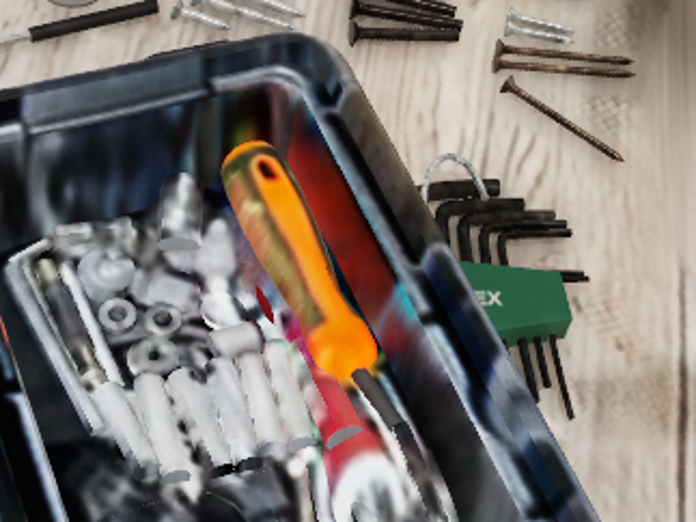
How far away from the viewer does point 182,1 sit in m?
0.472

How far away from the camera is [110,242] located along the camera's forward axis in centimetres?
37.1

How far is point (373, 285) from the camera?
344 mm

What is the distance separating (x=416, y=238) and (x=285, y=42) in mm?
69

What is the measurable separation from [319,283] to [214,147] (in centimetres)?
5.1

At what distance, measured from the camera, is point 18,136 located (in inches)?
13.56

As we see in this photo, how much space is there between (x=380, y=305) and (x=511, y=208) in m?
0.103

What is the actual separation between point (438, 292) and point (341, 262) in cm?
4.0

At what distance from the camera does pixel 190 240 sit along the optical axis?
36.7 cm

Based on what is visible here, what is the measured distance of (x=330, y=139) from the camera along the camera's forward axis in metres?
0.356

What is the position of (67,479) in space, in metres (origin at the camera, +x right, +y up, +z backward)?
(-0.066, -0.052, -0.324)

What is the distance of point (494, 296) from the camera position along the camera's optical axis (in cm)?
40.4

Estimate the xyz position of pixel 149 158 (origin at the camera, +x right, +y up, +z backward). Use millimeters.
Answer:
(-52, 27, -366)

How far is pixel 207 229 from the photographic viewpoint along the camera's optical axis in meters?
0.373

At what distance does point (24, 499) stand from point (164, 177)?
11.6cm

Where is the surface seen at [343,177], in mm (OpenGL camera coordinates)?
(-1, 21, -349)

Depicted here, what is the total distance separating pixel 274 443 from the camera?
33.3 centimetres

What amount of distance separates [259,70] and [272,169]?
2.6cm
